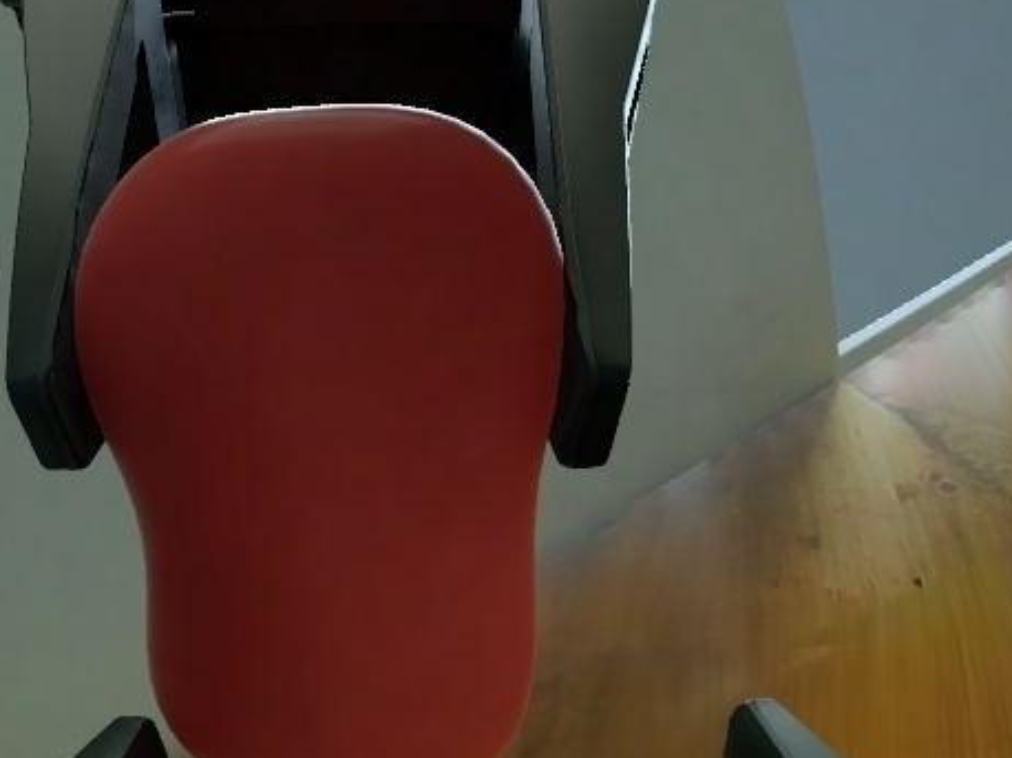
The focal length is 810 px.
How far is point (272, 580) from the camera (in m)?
0.08
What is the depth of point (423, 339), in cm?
7.0
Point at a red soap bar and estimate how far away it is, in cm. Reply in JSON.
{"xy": [398, 365], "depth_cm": 7.1}
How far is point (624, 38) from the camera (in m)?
0.09
